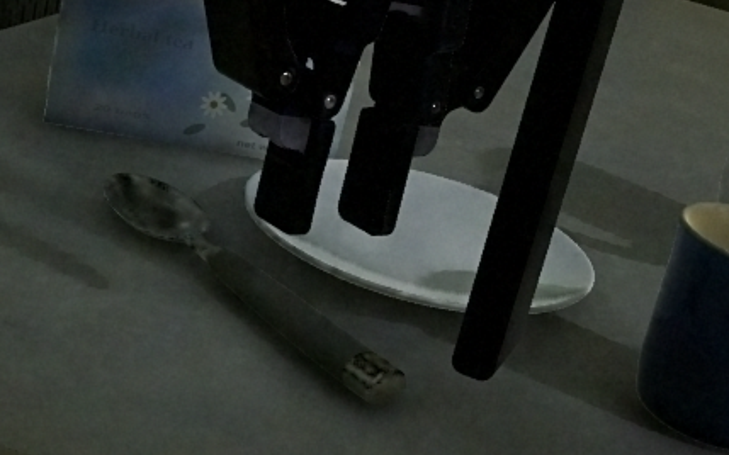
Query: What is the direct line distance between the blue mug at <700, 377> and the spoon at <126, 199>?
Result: They're about 22.3cm apart.
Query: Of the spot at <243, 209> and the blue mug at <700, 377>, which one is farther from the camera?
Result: The spot at <243, 209>.
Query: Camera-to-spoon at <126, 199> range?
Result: Its depth is about 54.8cm.
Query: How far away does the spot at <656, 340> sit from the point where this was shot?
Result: That's 48.0cm.
